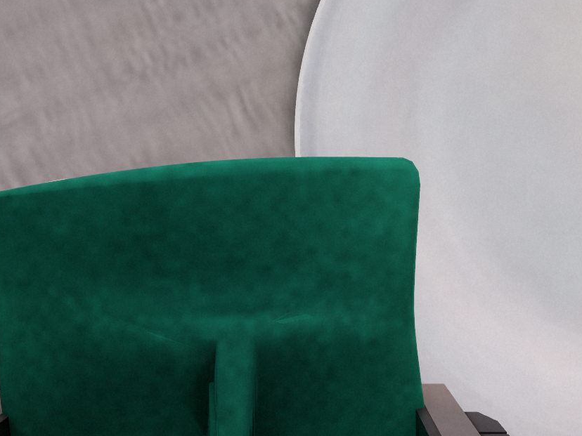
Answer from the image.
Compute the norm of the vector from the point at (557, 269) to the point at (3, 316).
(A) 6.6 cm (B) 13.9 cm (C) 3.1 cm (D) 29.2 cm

B

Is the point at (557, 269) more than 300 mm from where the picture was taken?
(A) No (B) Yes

A

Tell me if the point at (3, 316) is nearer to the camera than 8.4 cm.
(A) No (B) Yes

A

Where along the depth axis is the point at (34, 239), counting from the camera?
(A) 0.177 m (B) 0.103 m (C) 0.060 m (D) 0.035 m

B

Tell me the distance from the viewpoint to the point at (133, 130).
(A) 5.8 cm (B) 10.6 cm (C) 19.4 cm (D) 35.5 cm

C

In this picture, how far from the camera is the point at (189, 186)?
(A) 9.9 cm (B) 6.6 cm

A

